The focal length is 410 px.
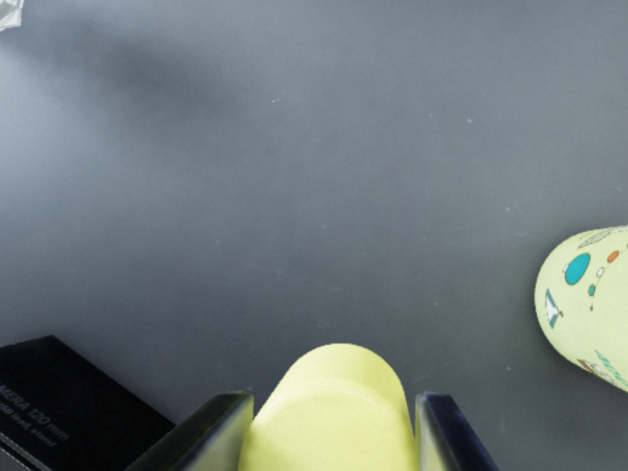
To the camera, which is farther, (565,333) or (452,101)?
(452,101)

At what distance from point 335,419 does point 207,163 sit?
0.723ft

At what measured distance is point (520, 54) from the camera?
24.1cm

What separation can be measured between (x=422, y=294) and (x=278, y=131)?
13.3 centimetres

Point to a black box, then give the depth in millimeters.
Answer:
(54, 398), 225 millimeters

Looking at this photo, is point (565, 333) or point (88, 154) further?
point (88, 154)

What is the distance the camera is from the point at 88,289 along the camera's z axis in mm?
272

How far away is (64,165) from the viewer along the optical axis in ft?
0.91

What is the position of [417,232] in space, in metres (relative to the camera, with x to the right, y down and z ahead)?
(0.064, -0.002, 0.245)

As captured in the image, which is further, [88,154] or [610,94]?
[88,154]

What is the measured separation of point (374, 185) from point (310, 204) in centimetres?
4.1

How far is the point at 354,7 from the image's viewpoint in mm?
258

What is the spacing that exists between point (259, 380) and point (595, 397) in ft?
0.64

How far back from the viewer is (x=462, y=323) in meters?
0.24

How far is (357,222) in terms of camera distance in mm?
250

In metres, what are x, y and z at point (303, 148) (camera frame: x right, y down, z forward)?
(-0.005, -0.054, 0.258)

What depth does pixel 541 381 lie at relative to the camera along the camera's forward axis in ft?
0.75

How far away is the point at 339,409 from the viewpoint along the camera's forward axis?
2.76 inches
